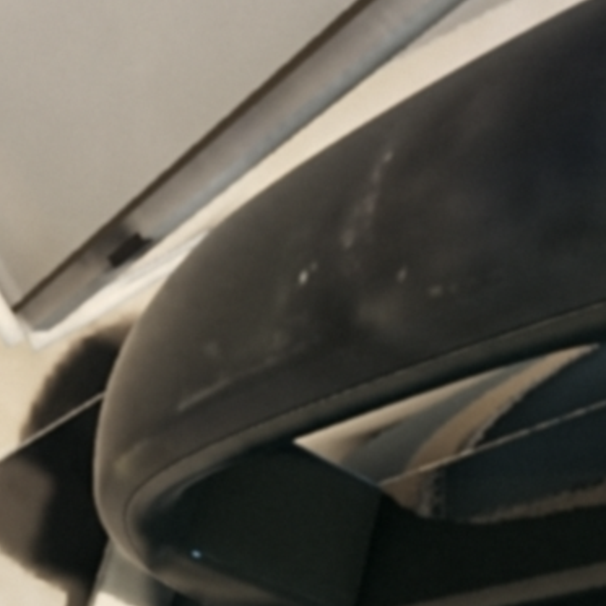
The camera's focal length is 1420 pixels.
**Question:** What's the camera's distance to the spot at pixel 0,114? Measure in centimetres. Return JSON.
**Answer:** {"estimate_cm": 22.7}

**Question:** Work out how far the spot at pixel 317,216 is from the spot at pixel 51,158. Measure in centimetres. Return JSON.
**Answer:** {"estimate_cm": 9.2}

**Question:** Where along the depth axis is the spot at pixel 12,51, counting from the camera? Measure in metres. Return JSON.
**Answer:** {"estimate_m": 0.217}

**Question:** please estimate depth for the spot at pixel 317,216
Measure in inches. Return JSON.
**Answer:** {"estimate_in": 5.5}

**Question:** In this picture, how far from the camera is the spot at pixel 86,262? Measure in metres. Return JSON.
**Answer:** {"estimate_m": 0.229}

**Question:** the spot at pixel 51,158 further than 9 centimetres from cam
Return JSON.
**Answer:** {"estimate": true}

